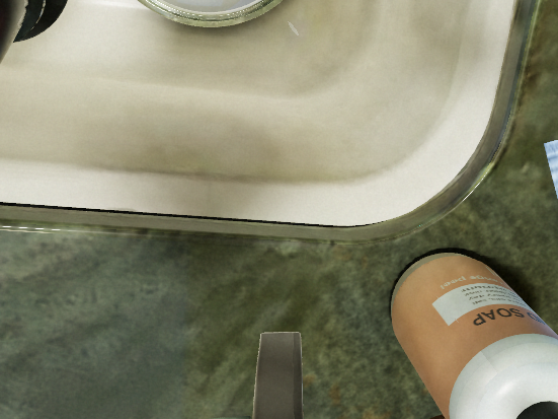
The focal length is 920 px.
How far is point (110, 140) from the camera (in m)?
0.521
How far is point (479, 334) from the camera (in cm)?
41.3
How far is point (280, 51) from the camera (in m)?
0.662
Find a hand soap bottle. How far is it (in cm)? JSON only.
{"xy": [497, 359], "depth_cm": 39.3}
